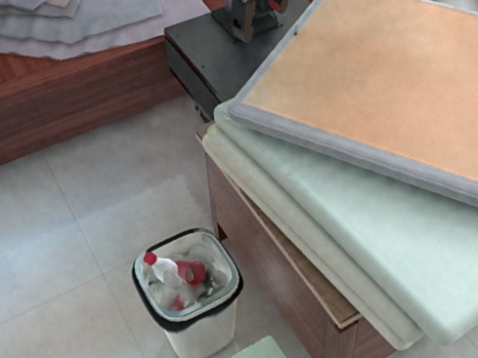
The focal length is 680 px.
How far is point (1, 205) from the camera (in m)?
2.290
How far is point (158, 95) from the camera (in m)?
2.547
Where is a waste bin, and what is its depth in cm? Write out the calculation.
Position in the image: (192, 266)
Edges: (164, 240), (225, 346)
Size in the image = √((225 - 164)² + (346 - 240)²) = 122 px
Physical size ≈ 34.5 cm
Depth = focal length · physical size / size in the image = 680 · 34.5 / 122 = 192.3 cm
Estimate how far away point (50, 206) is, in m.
2.285
